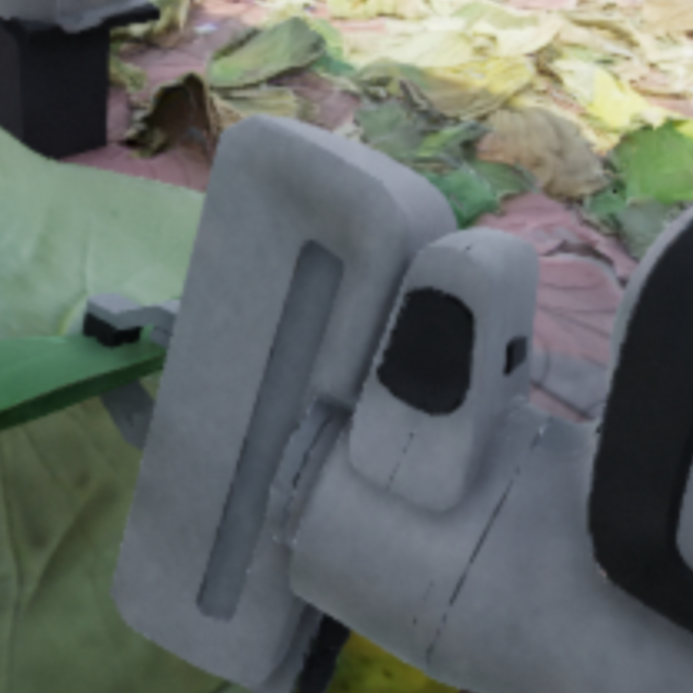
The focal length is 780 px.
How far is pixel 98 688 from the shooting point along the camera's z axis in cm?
48.8

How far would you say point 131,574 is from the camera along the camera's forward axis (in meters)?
0.289

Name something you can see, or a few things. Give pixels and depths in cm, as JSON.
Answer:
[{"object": "scattered wilted leaves", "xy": [604, 44], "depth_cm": 179.9}, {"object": "wilted leaf", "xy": [454, 88], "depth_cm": 149.1}]

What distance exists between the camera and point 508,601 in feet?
0.675

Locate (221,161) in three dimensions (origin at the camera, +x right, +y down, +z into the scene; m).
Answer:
(-0.041, -0.057, 0.241)

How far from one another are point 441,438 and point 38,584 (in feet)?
1.361

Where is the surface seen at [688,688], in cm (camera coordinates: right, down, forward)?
(7.5, 7.8, 19.0)

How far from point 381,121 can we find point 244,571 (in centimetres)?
116.8

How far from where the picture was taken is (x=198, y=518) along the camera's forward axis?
271 millimetres

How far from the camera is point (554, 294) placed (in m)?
1.143

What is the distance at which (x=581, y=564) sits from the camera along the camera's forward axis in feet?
0.660

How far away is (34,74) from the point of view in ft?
3.276

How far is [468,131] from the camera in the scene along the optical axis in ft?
4.379

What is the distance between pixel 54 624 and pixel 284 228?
39.7 cm
